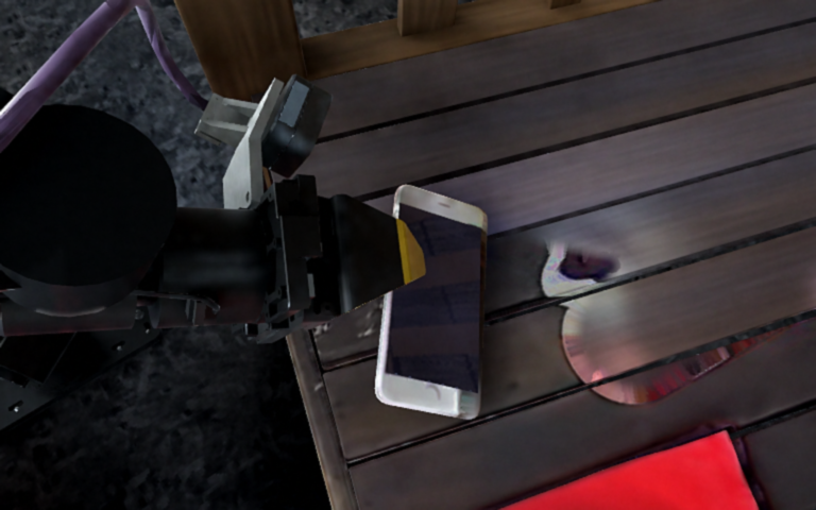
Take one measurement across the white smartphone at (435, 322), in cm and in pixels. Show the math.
True span ≈ 13.0 cm
Edge pixels: (426, 412), (448, 197)
Span in the image = √((448 − 426)² + (412 − 197)²) = 216 px
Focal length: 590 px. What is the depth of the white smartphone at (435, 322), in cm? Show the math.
Depth = focal length × true span ÷ span in the image = 590 × 13.0 ÷ 216 = 35.5 cm
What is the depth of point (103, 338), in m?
0.64
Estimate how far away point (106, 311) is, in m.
0.24
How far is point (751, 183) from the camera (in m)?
0.41
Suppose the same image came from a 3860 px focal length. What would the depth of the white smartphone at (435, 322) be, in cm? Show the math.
Depth = focal length × true span ÷ span in the image = 3860 × 13.0 ÷ 216 = 232.3 cm
